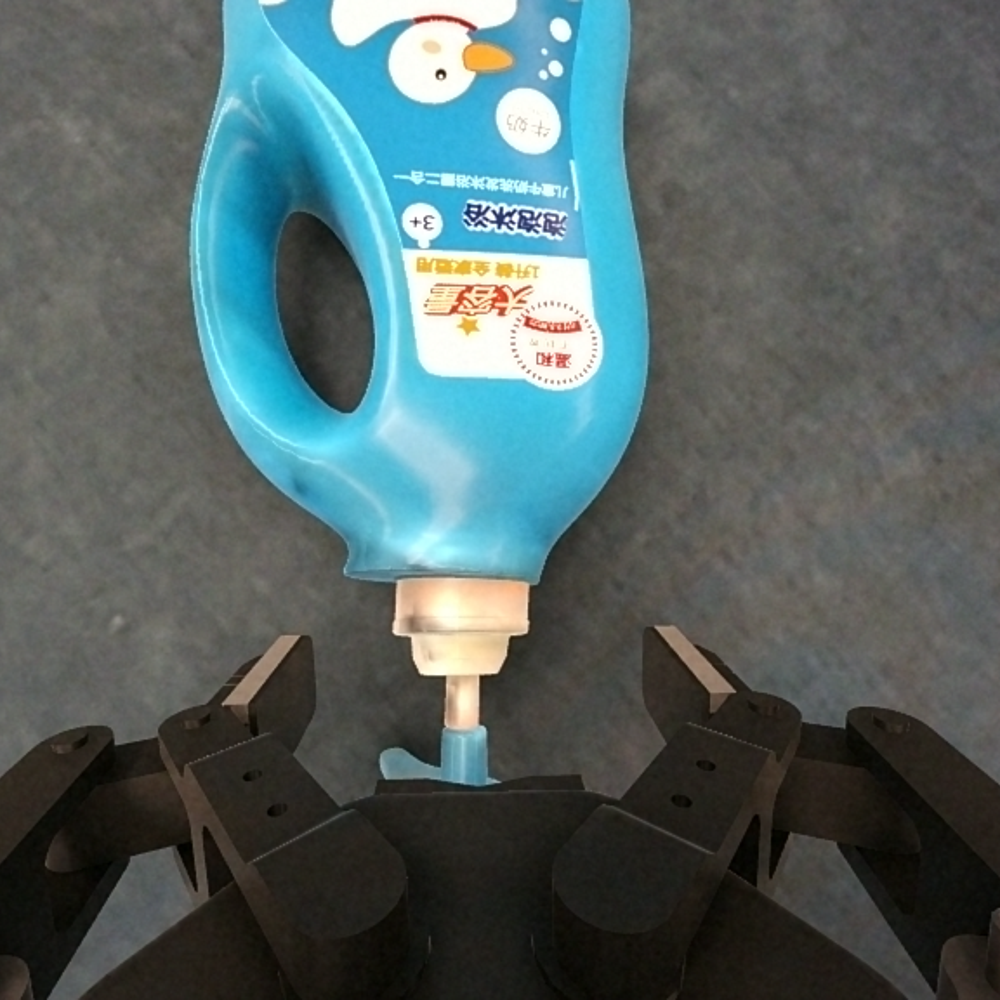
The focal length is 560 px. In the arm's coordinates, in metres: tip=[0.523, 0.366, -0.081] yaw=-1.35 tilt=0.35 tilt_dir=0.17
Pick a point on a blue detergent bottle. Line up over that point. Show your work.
Blue detergent bottle: pixel (528, 167)
Going straight down, the gripper lands at: (477, 651)
Gap right in the picture: about 0.016 m
Gap up in the picture: about 0.127 m
Picture right, in the arm's axes = (cos(yaw), sin(yaw)) = (cos(-1.35), sin(-1.35)) = (0.219, -0.976)
Picture up, in the arm's axes = (-sin(yaw), cos(yaw)) = (0.976, 0.219)
Move = gap right * picture right + gap up * picture up = 0.016 * (0.219, -0.976) + 0.127 * (0.976, 0.219) = (0.127, 0.012) m
Goal = tip + move = (0.523, 0.366) + (0.127, 0.012) = (0.650, 0.378) m
Length of the move = sqrt(0.127^2 + 0.012^2) = 0.128 m
Lined up before the move (within 0.02 m)? 0.128 >= 0.02, so no
